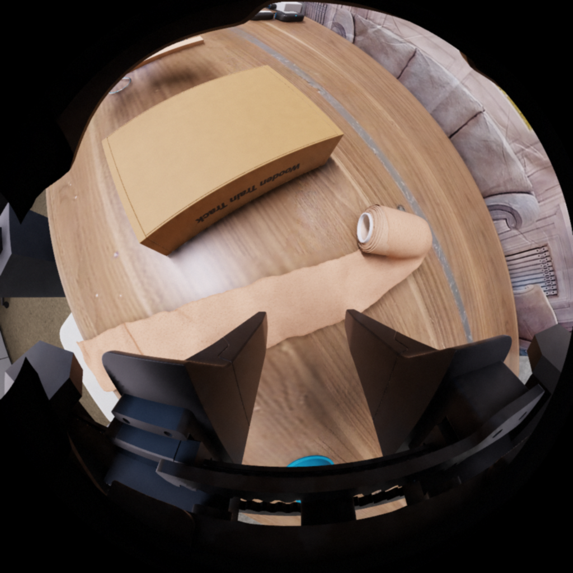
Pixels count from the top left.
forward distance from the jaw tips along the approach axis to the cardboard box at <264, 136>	96 mm
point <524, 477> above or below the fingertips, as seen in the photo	below
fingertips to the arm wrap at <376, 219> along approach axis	103 mm
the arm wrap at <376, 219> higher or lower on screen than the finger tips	higher
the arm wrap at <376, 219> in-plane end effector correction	right 75 mm and up 49 mm
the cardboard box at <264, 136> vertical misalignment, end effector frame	up 123 mm
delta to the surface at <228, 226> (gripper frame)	left 73 mm, up 37 mm and forward 119 mm
